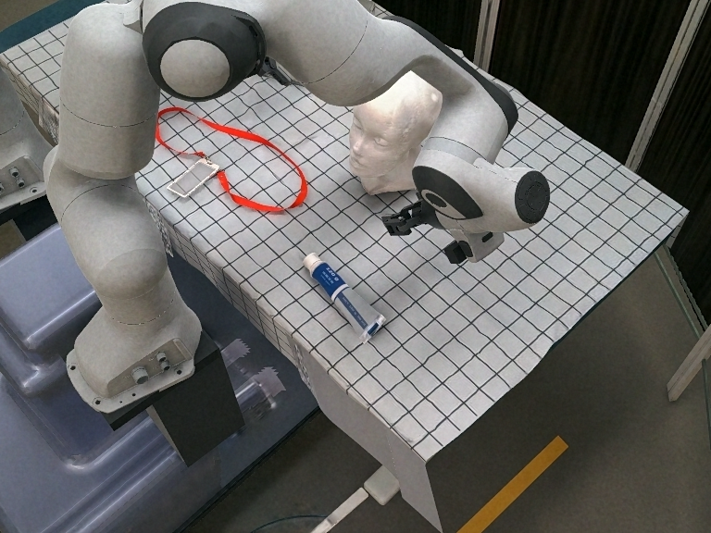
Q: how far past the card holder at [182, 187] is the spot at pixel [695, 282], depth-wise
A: 0.33 metres more distance.
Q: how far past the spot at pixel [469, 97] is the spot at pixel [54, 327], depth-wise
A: 0.31 metres more distance.
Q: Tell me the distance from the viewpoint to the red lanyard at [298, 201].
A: Roughly 1.48 metres.
